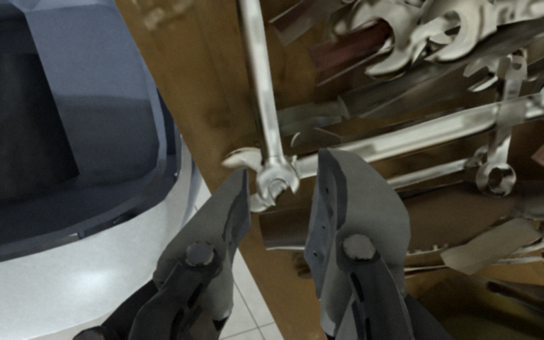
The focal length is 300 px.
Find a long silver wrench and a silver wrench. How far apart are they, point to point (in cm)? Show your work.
Long silver wrench: at (477, 117), depth ≈ 18.5 cm
Silver wrench: at (270, 139), depth ≈ 19.4 cm
Difference in the image plane ≈ 12.8 cm
Depth difference = 19.4 − 18.5 = 0.9 cm
Total distance = √(difference in the image plane² + depth difference²) = √(12.8² + 0.9²) = 12.8 cm
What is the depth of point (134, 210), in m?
0.49
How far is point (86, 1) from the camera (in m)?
0.36
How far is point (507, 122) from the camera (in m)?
0.18
